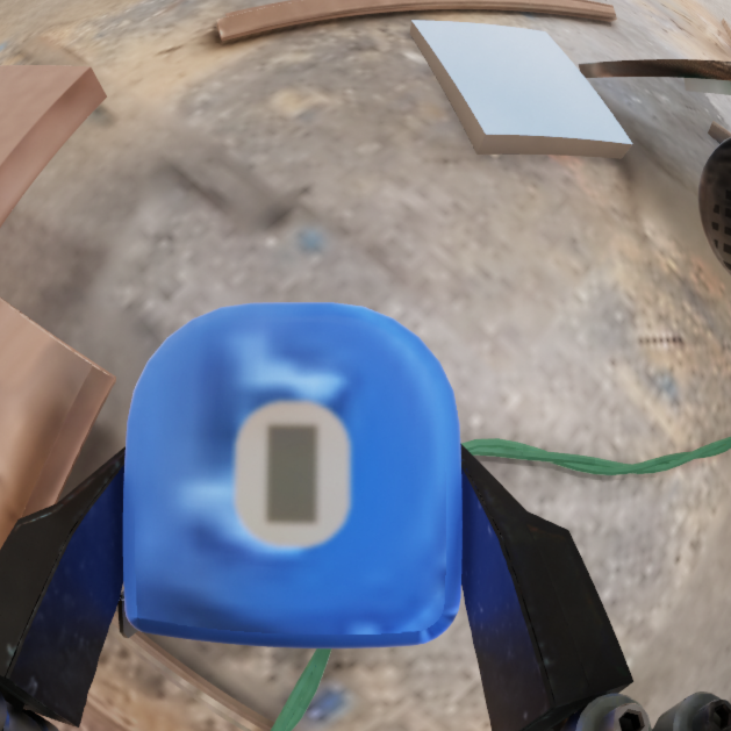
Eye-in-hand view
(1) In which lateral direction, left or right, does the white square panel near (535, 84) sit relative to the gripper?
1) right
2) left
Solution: 1
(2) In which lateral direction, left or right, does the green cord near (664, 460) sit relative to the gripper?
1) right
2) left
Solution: 1
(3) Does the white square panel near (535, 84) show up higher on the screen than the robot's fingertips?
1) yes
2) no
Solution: 1
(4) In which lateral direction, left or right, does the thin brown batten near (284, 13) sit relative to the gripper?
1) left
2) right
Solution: 1
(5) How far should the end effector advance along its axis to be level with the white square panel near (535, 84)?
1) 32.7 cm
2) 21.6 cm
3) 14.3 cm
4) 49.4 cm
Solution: 2
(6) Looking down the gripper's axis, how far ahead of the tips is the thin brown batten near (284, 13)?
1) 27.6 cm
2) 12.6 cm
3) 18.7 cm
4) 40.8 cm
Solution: 1
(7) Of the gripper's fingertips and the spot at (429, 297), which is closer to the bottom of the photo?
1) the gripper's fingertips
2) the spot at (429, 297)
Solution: 1
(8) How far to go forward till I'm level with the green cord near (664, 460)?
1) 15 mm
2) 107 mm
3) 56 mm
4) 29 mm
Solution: 3
